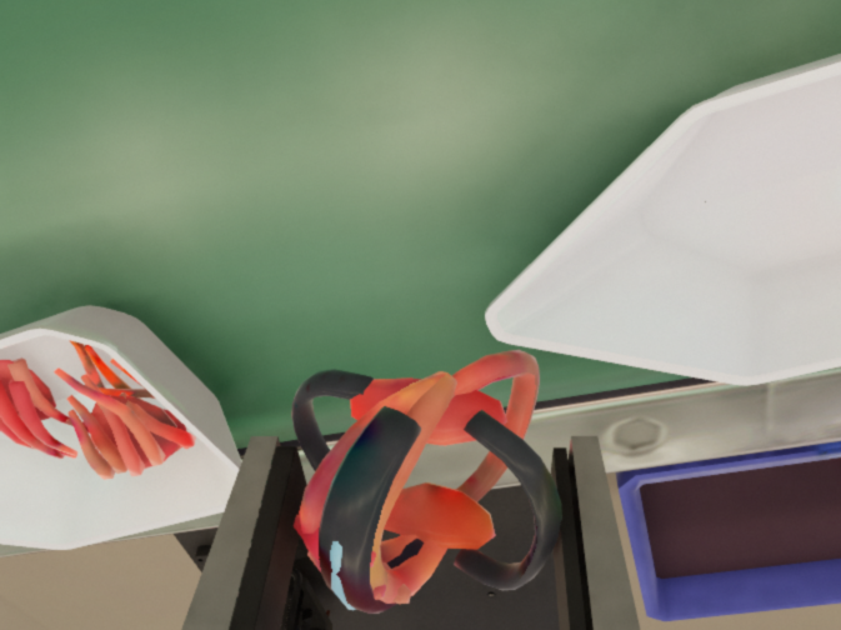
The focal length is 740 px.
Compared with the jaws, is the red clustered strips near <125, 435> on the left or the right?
Going by the photo, left.
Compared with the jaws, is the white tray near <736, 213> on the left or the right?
Going by the photo, right.
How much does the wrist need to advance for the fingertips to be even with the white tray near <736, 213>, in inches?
The white tray near <736, 213>: 3.1 in.
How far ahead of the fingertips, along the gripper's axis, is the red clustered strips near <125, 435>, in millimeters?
63 mm more.
